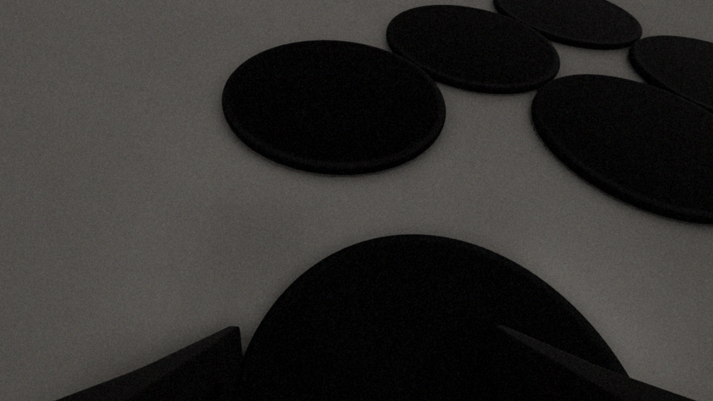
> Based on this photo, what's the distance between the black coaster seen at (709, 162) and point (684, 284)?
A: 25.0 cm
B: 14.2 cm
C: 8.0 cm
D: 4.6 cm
C: 8.0 cm
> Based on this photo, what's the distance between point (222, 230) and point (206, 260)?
1.3 cm
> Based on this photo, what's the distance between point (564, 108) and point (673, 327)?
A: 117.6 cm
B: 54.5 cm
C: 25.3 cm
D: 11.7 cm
D: 11.7 cm
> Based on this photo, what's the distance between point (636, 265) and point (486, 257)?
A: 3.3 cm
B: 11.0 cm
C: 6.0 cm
C: 6.0 cm
